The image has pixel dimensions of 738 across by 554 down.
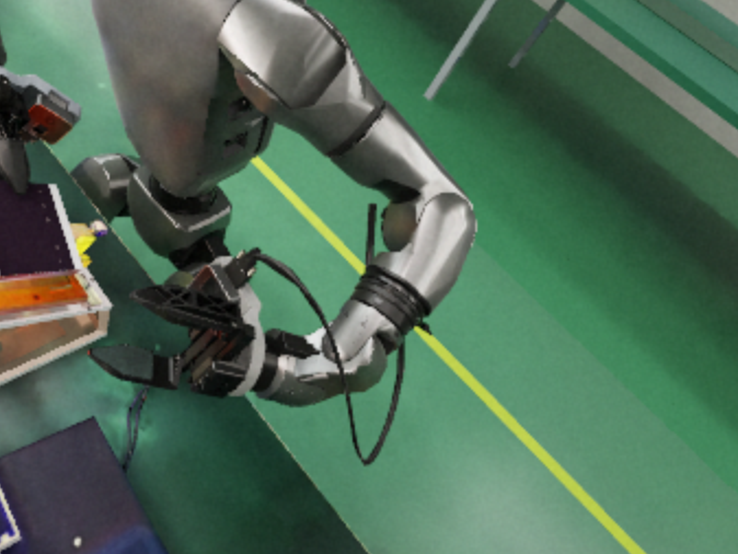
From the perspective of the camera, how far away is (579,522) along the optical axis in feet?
5.402

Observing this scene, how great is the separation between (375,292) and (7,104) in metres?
0.362

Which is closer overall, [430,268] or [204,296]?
[204,296]

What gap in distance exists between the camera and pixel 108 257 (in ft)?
1.955

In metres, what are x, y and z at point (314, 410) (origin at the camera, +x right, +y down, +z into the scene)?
(-0.164, 0.371, 1.429)

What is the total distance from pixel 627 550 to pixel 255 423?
1.528m

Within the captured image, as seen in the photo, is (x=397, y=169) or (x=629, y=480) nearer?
(x=397, y=169)

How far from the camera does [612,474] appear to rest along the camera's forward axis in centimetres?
182.2

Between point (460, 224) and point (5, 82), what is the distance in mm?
403

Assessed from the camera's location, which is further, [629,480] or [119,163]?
[629,480]

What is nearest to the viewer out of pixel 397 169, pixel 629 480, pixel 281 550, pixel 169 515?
pixel 397 169

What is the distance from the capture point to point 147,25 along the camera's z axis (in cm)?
40.5

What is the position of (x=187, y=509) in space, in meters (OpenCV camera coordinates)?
(-0.181, 0.229, 0.484)

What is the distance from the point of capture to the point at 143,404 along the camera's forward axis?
518mm

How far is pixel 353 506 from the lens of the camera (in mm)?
1328

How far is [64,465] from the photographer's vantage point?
426 mm

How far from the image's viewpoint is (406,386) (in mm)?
1631

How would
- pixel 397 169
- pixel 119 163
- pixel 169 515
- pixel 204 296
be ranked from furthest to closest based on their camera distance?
pixel 119 163 → pixel 169 515 → pixel 397 169 → pixel 204 296

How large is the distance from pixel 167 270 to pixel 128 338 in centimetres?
96.5

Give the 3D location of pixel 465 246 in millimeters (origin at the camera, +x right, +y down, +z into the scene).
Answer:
(77, -26, 477)

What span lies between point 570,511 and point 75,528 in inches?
61.61

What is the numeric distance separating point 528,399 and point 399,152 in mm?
1572

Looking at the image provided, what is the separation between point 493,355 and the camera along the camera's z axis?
1.887 metres
